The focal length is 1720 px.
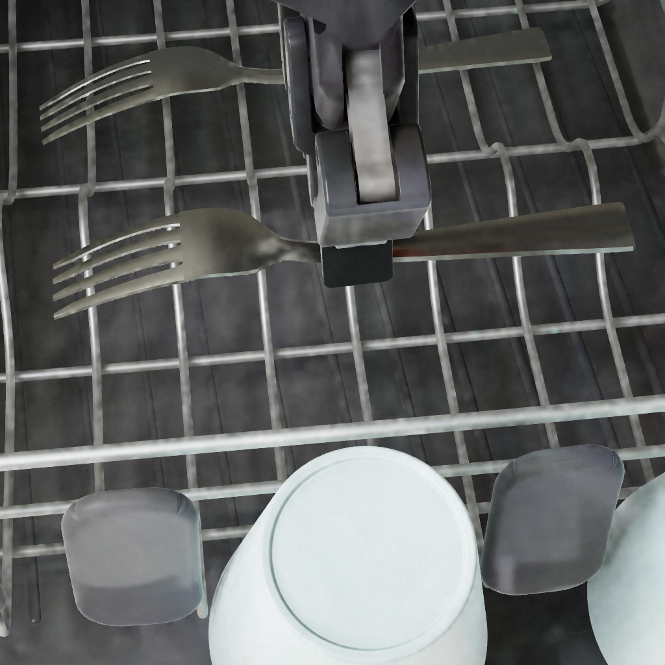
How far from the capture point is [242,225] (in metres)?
0.53

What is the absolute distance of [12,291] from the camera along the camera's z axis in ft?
2.25

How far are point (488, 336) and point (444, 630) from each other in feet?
0.68

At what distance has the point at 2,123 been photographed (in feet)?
2.45

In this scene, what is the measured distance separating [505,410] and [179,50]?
25.7cm

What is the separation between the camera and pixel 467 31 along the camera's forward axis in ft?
2.58

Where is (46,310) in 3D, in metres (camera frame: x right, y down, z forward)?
(-0.113, -0.009, 0.680)

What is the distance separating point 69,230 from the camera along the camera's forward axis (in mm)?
707

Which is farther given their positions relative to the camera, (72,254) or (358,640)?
(72,254)

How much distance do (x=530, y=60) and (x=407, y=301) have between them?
0.369 feet

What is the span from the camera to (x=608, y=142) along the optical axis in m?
0.68

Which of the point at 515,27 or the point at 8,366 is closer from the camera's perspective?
the point at 8,366

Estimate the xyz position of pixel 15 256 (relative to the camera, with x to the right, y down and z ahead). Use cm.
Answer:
(-12.9, -3.1, 69.8)

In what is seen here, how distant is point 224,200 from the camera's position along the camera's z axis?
71.8 centimetres

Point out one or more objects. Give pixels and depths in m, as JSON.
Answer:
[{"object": "dish rack", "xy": [148, 532], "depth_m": 0.475}, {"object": "fork", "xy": [221, 241], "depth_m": 0.522}]

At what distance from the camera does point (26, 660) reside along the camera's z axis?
58.2 centimetres

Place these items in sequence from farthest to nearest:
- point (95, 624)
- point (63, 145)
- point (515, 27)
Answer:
point (515, 27) > point (63, 145) > point (95, 624)

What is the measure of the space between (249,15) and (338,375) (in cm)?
21.4
